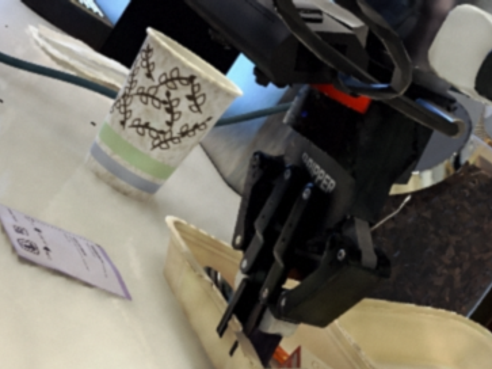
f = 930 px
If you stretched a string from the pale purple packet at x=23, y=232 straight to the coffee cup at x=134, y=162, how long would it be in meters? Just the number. 0.21
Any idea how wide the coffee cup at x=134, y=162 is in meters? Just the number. 0.07
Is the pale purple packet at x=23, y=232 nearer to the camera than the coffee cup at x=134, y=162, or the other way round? pale purple packet
